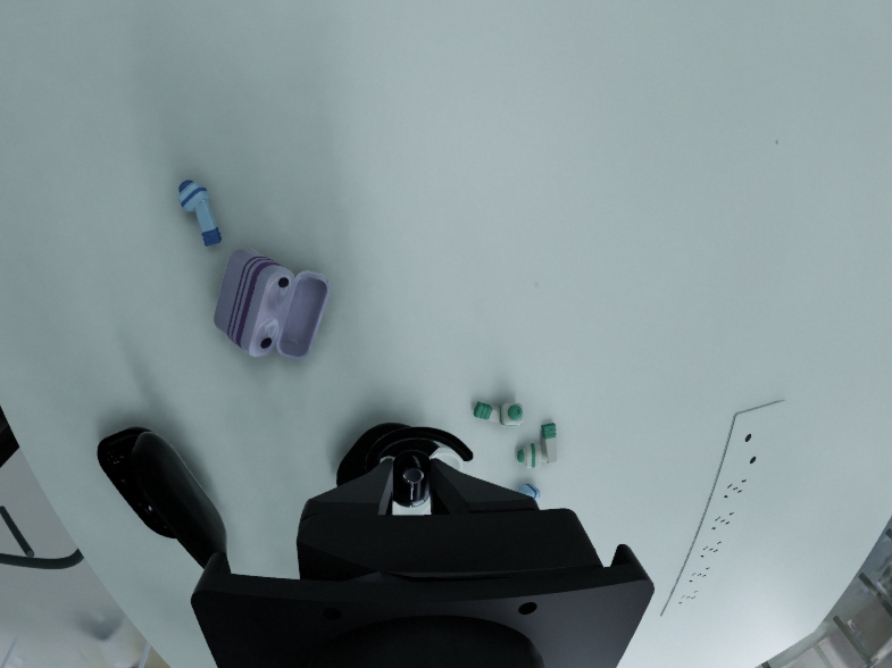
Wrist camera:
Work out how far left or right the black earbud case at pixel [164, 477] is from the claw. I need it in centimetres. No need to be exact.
13 centimetres to the left
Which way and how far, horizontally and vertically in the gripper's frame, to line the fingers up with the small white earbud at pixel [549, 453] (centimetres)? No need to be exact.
9 centimetres to the right, 4 centimetres down
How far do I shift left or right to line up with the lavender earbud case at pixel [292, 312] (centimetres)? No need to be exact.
6 centimetres to the left
